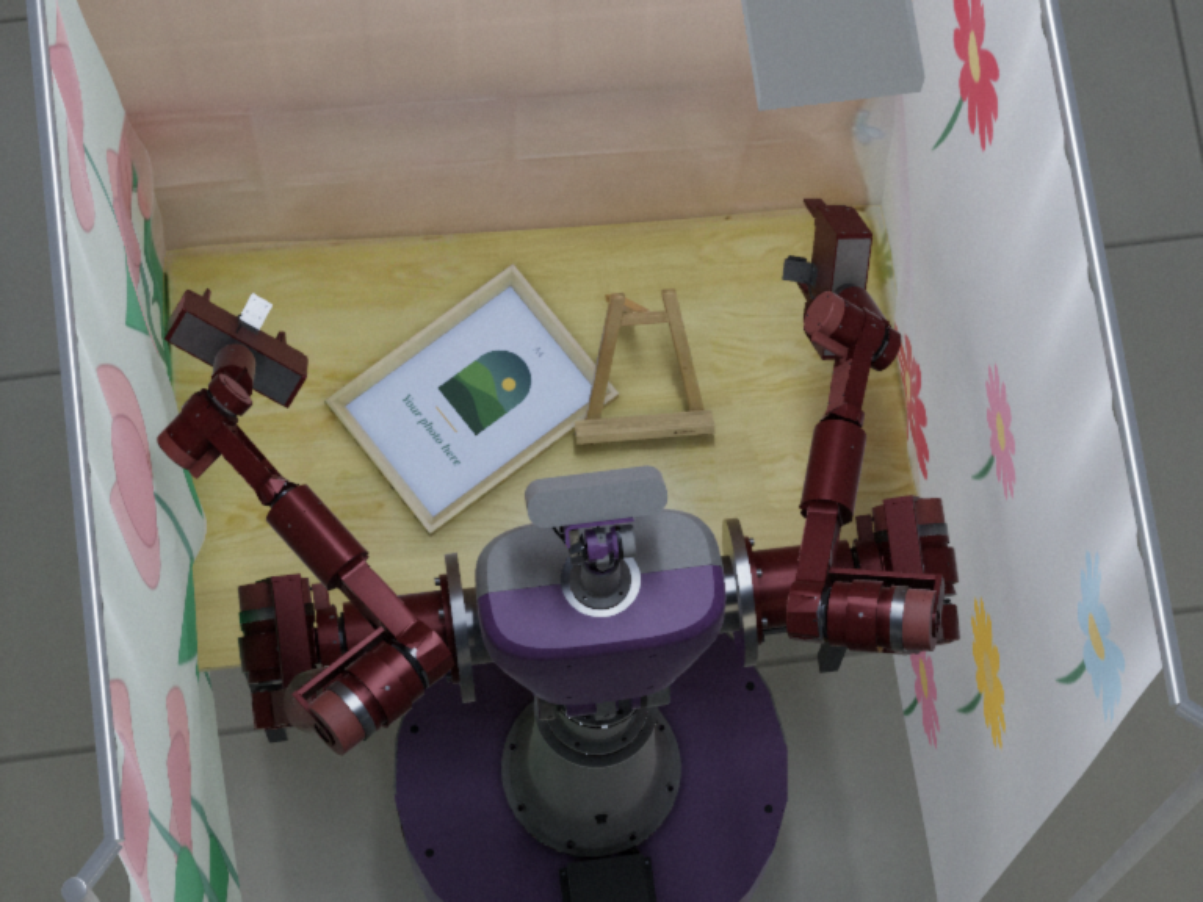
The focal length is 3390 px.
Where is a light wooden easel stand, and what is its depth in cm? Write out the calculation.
Position in the image: (646, 428)
Edge pixels: (634, 302), (645, 438)
Size in pixels = sqrt((645 - 634)^2 + (438 - 302)^2) = 136 px
True size ≈ 18.0 cm
Depth = focal length * true size / size in pixels = 3390 * 18.0 / 136 = 448.7 cm
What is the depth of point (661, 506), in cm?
374.5
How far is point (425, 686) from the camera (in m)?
3.612
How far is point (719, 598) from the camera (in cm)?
387.7
